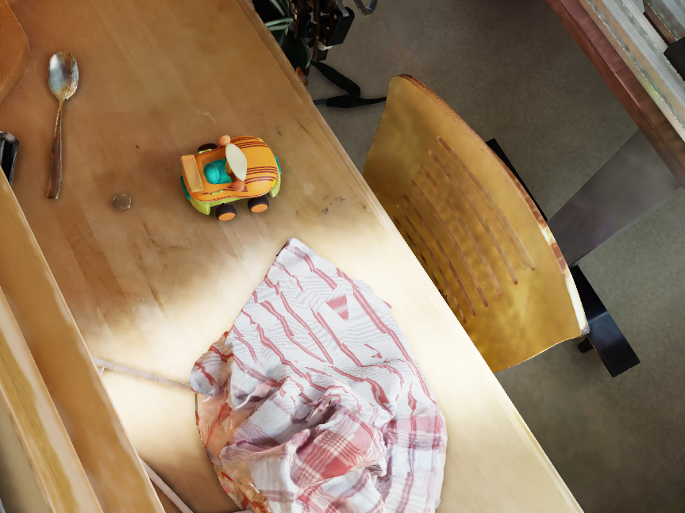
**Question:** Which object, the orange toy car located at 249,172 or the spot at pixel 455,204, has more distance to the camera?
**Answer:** The spot at pixel 455,204.

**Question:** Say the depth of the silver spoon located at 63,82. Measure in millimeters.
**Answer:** 873 mm.

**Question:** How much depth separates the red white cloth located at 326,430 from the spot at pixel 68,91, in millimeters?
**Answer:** 256 mm.

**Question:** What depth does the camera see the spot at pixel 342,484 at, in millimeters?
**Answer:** 638 mm.

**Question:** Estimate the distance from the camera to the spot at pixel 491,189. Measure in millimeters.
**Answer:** 810 mm.

